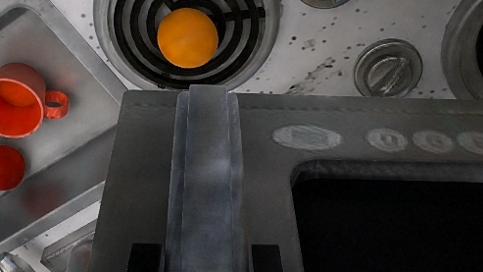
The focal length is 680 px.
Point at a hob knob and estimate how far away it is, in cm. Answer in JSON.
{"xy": [394, 71], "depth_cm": 50.7}
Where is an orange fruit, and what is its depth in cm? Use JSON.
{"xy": [178, 38], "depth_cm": 45.4}
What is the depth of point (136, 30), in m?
0.485
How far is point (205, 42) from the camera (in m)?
0.458
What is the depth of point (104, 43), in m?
0.498
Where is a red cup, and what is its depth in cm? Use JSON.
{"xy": [23, 90], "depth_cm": 60.4}
